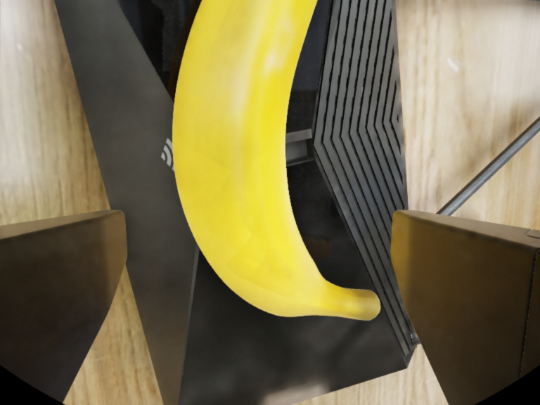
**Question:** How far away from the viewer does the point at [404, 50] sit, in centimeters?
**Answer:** 26.5

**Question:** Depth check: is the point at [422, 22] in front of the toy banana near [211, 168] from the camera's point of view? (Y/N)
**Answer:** N.

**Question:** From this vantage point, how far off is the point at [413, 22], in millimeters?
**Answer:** 262

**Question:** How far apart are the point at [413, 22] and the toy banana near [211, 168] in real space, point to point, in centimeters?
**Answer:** 14.6

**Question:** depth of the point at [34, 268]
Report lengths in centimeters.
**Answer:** 7.6

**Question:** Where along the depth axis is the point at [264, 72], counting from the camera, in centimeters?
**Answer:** 16.8

